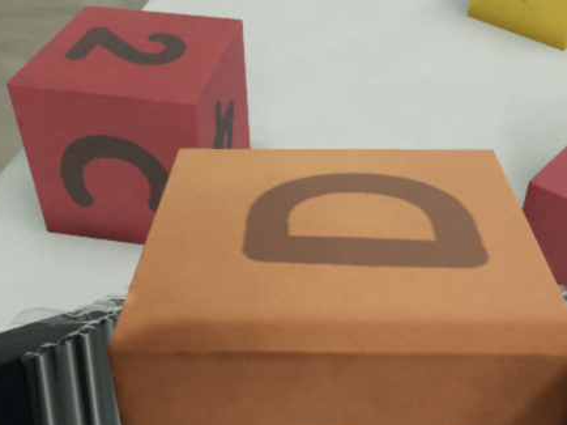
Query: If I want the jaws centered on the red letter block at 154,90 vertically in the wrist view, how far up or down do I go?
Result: 25 mm up
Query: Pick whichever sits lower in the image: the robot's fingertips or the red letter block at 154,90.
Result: the robot's fingertips
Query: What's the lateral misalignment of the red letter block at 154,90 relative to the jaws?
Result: 43 mm left
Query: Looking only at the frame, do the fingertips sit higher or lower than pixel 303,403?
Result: higher
